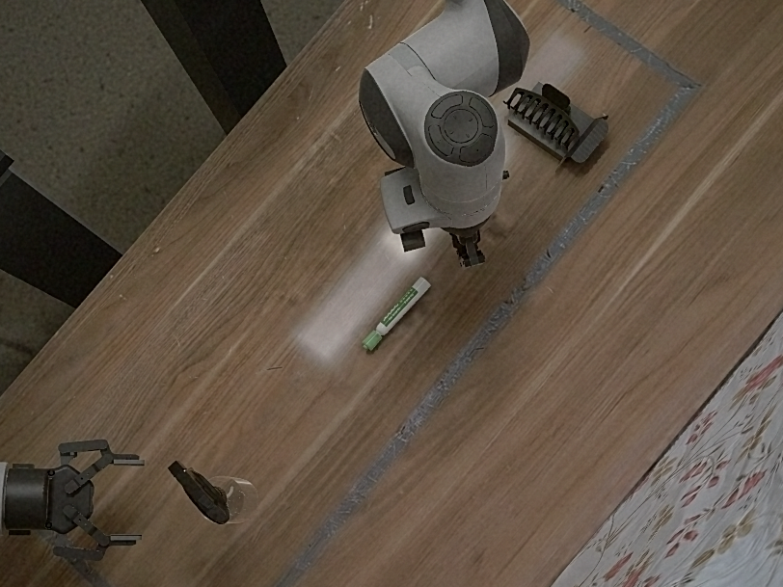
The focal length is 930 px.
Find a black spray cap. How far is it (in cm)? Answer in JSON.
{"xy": [215, 496], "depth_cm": 110.4}
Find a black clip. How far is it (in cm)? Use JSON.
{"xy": [562, 103], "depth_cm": 122.8}
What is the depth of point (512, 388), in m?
1.230
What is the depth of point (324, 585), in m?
1.228
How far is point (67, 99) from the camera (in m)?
2.371
